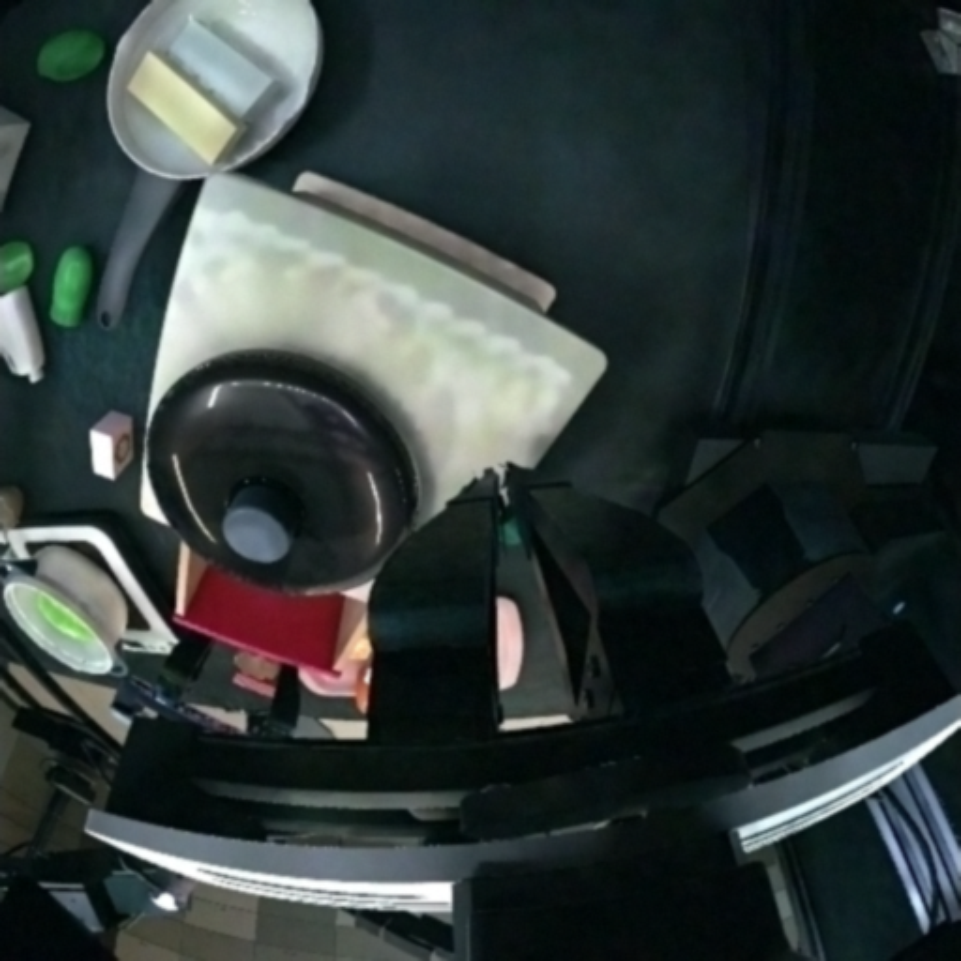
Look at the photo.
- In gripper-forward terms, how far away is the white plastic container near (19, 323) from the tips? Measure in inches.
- About 4.4 in.
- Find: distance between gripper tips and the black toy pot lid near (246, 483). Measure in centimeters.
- About 8.8 cm.
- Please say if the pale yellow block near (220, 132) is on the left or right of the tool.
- Left.
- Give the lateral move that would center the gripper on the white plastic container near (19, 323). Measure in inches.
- Left: 12.0 in.
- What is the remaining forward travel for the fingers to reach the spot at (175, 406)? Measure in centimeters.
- About 1.2 cm.
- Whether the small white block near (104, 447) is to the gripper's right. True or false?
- False.
